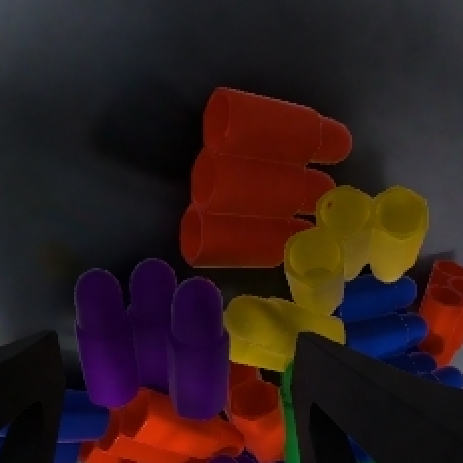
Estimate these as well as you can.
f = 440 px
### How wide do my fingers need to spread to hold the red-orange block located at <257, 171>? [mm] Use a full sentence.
Measured across, the red-orange block located at <257, 171> comes to 32 mm.

